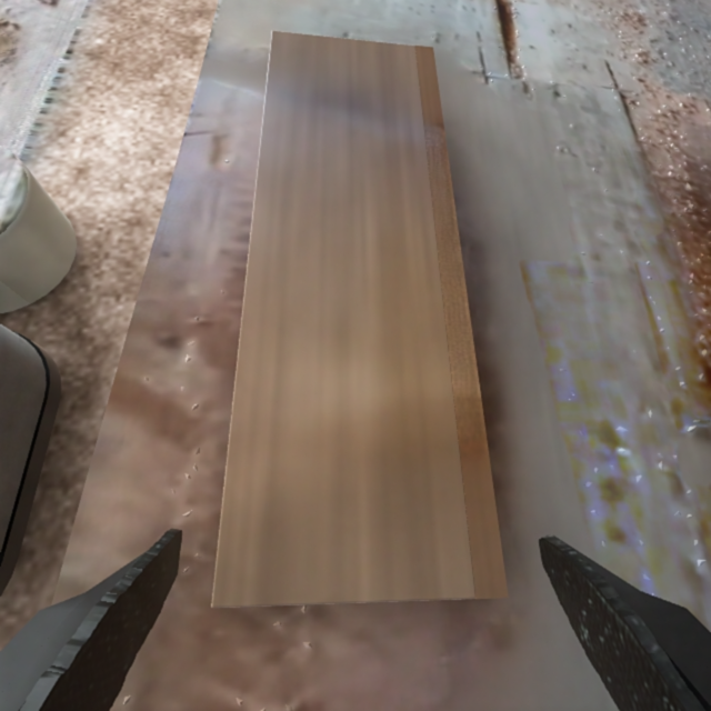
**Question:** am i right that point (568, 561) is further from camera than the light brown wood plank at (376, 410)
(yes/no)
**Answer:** No.

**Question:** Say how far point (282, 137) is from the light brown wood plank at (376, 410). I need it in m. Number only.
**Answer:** 0.122

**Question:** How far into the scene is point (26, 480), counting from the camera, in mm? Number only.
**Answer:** 742

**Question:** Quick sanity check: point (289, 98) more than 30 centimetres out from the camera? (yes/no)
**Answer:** No.

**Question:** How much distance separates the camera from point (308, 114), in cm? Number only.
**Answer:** 17.6

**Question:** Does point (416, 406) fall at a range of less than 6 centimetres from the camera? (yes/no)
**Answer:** No.

